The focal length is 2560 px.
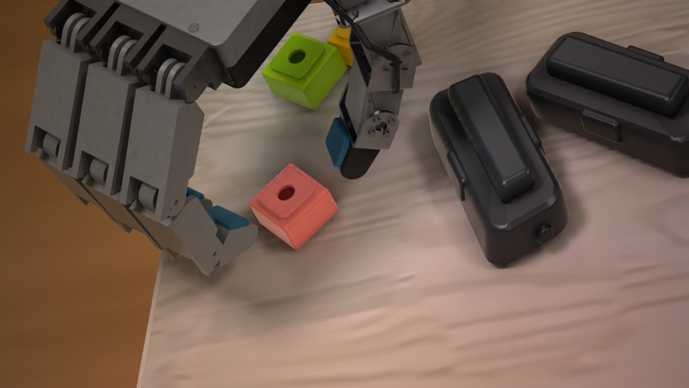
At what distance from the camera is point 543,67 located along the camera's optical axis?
1.326m

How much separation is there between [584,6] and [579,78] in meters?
0.090

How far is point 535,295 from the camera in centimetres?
127.5

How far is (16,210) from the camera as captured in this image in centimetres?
247.9

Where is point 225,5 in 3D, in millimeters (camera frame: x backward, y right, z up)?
(-1230, -57, 91)

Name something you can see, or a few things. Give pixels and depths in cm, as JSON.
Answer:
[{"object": "green brick", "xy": [300, 78], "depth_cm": 138.7}, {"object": "pink brick", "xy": [298, 205], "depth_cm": 133.2}]

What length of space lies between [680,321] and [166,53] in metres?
0.280

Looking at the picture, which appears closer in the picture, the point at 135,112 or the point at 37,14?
the point at 135,112

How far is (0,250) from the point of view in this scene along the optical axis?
96.62 inches

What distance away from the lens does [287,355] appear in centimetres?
130.4

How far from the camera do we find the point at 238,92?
142.7 cm

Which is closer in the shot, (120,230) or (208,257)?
(208,257)

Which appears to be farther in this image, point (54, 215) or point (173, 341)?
point (54, 215)

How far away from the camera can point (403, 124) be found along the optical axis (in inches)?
54.01

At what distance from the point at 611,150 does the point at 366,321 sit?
0.504ft

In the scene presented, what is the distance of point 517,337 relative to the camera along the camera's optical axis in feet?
4.144

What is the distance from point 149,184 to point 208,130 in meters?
0.179

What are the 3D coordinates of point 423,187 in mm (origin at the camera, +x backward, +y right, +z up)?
(-1341, 41, 3)
